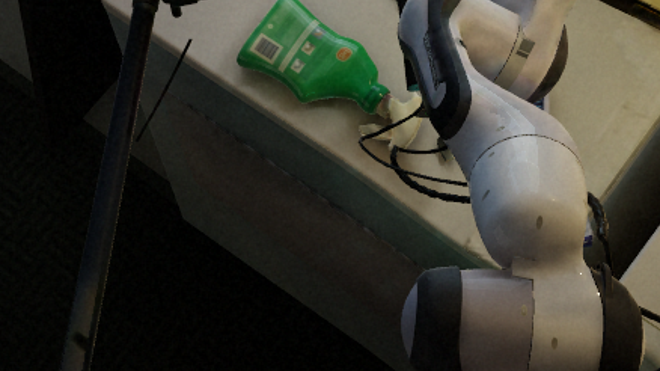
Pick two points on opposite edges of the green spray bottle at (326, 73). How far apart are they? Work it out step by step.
Physical span ≈ 20.1 cm
Edge pixels: (258, 24), (376, 109)
Span in the image = √((376 - 258)² + (109 - 24)²) = 145 px
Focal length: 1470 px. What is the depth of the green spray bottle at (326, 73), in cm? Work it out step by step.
Distance from the camera = focal length · physical span / span in the image = 1470 · 20.1 / 145 = 203.8 cm
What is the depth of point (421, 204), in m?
1.948
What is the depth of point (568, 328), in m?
1.296
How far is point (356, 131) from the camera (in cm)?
200.0
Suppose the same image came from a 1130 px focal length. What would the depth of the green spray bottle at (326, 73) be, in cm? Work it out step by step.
Distance from the camera = focal length · physical span / span in the image = 1130 · 20.1 / 145 = 156.6 cm
